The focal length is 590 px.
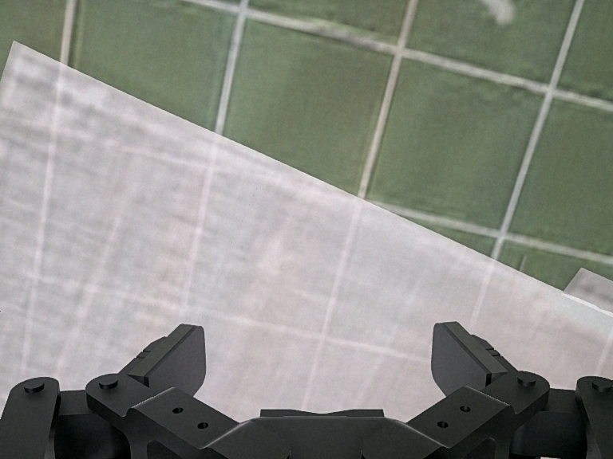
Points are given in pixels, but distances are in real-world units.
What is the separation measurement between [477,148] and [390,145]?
28 mm

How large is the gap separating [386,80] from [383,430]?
4.26 inches

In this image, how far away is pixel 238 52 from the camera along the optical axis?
0.183 meters

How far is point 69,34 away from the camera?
18.0 centimetres

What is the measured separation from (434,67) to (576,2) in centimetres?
4.7

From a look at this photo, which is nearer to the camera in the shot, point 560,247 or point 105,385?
point 105,385

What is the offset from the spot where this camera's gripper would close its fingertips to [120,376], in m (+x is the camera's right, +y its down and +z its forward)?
(-0.055, 0.003, -0.054)

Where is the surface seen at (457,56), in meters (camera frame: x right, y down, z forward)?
(0.047, -0.054, 0.184)

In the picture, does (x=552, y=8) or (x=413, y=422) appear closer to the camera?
(x=413, y=422)

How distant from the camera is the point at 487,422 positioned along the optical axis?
134mm

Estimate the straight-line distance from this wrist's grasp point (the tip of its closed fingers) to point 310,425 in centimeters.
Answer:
7.4

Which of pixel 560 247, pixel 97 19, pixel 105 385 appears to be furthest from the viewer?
pixel 560 247

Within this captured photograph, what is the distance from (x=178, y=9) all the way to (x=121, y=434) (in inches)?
4.87

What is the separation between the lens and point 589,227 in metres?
0.200

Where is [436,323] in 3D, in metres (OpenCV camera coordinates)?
(0.044, 0.031, 0.199)

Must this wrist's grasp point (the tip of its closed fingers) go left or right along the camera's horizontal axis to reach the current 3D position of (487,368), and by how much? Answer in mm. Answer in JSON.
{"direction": "right", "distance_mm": 47}

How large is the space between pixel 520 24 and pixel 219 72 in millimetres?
94

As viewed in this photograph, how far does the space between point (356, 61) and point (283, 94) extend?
2.5cm

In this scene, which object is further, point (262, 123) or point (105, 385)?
point (262, 123)

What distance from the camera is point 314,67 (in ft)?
0.605

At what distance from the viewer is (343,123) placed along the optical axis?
18.9 cm

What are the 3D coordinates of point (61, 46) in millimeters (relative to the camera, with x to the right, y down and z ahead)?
(-75, -56, 181)

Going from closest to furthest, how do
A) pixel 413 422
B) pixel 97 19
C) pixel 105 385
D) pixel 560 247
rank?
pixel 413 422, pixel 105 385, pixel 97 19, pixel 560 247

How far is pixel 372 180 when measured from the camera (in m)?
0.194

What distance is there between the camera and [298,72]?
18.5cm

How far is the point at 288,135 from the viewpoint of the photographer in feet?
0.623
